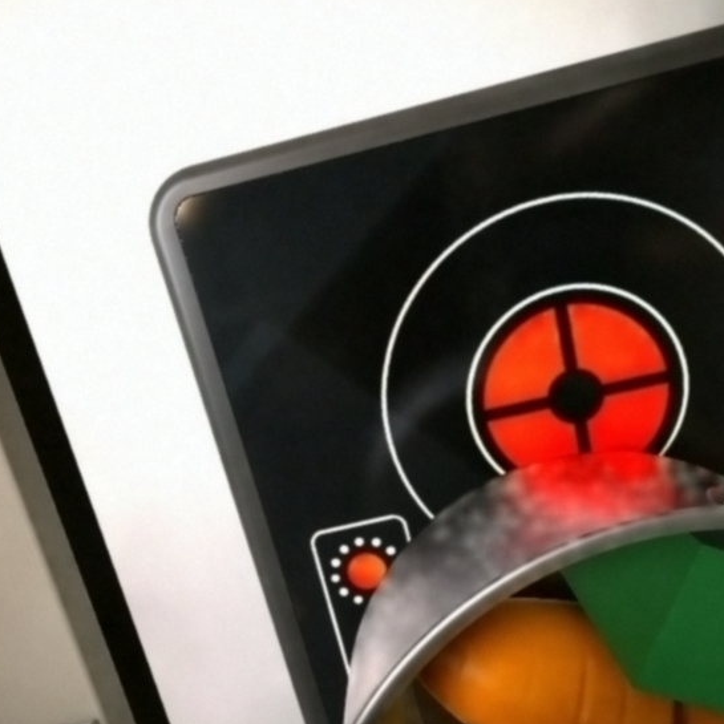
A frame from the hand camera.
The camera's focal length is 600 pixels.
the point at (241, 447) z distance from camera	17.0 centimetres
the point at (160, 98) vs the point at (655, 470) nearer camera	the point at (655, 470)
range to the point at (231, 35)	15.7 centimetres
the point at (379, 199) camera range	15.7 centimetres
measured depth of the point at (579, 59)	15.3 centimetres
